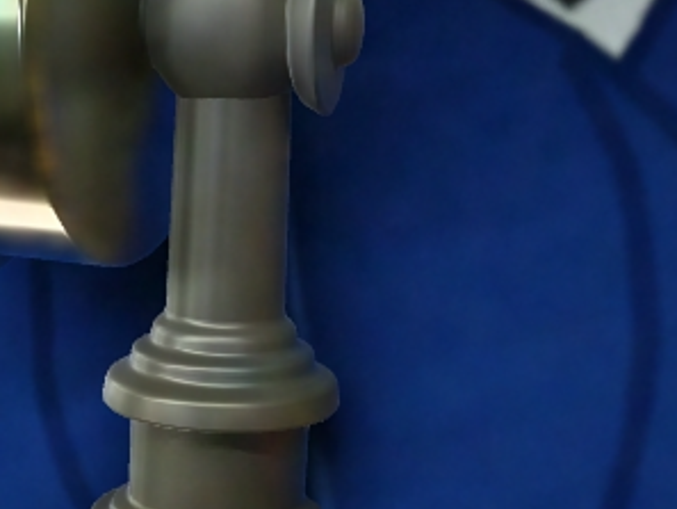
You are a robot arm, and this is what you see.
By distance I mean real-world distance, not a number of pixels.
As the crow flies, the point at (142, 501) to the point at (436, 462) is 31 mm.
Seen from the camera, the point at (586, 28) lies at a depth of 164 mm.
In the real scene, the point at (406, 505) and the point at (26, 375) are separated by 50 mm, point to point.
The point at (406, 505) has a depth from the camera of 158 mm.
